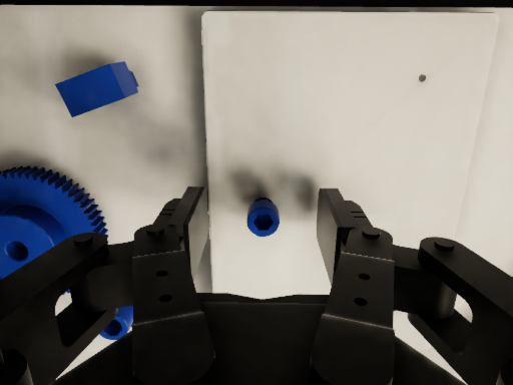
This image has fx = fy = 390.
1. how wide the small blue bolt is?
12 mm.
